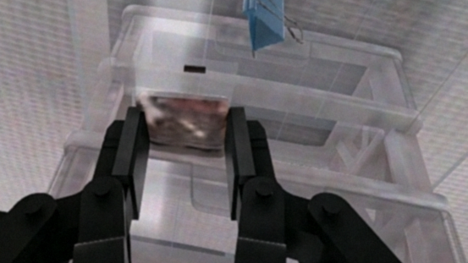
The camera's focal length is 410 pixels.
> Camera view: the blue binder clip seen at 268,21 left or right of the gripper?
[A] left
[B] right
[B]
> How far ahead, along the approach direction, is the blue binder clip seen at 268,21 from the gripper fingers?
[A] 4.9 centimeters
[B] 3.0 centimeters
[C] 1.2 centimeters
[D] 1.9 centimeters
[A]
